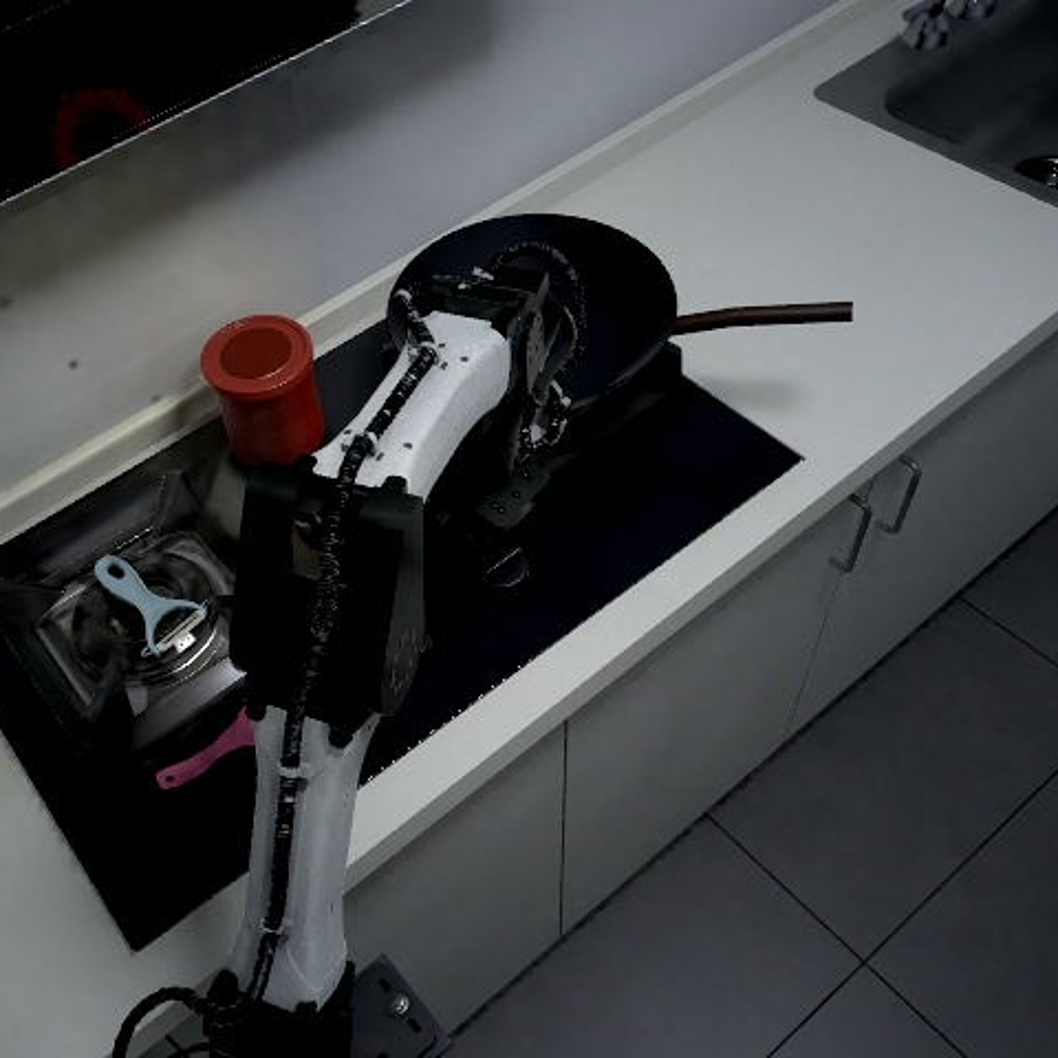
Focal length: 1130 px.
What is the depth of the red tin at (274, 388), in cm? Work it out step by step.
Physical size ≈ 9.6 cm
Opposite edges: (216, 397), (315, 383)
Size in the image = √((315 − 216)² + (397 − 383)²) = 100 px
Depth = focal length × physical size ÷ size in the image = 1130 × 9.6 ÷ 100 = 108.5 cm
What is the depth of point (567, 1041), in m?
1.54
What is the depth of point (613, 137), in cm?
139.2
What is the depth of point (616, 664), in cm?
99.1
